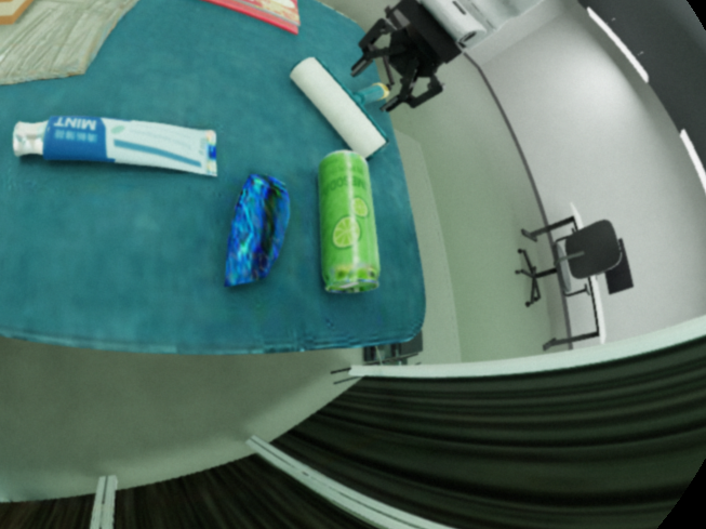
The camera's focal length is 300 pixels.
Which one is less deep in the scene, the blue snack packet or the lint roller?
The blue snack packet
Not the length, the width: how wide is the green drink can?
5.6 cm
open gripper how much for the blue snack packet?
5.0 cm
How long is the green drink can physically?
15.3 cm
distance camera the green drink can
27.2 cm
